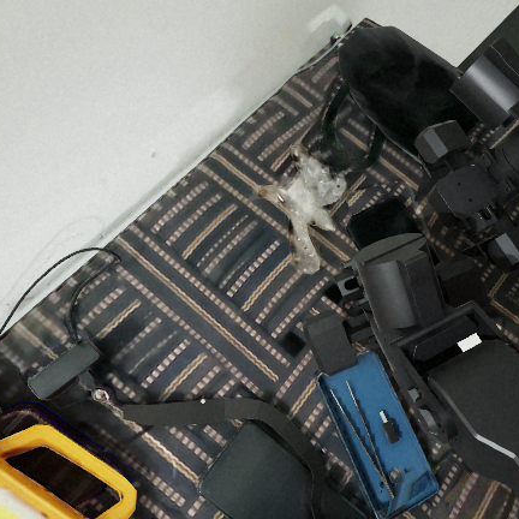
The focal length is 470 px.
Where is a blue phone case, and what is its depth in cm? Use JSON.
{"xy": [379, 388], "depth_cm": 55.5}
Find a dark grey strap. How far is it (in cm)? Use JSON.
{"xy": [154, 415], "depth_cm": 49.7}
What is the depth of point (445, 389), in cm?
30.2
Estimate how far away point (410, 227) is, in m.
0.614
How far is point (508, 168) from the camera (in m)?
0.469
